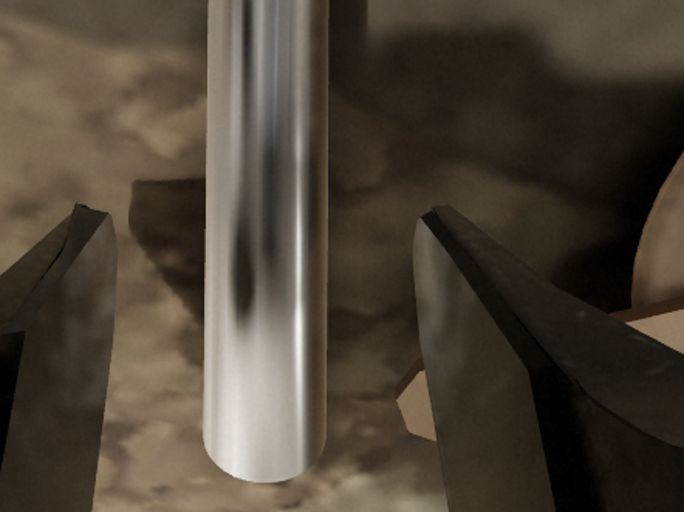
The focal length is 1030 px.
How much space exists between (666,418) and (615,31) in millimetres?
82

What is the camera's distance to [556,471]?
90mm

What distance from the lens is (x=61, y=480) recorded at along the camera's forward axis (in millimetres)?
114

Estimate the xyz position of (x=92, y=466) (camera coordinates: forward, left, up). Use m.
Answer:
(0.133, 0.032, -0.027)

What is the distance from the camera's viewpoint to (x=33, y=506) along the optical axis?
101 mm

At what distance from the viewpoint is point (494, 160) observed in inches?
6.25

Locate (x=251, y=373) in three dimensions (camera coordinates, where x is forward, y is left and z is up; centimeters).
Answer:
(15.7, 1.4, -1.7)

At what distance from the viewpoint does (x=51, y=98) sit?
0.146 m

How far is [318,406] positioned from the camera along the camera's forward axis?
0.168 meters

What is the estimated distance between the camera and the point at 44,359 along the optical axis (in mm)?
102

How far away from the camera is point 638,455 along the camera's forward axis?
0.076 metres

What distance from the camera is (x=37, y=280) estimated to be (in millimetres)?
112

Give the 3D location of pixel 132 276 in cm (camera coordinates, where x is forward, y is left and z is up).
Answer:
(16.9, 3.5, -0.3)
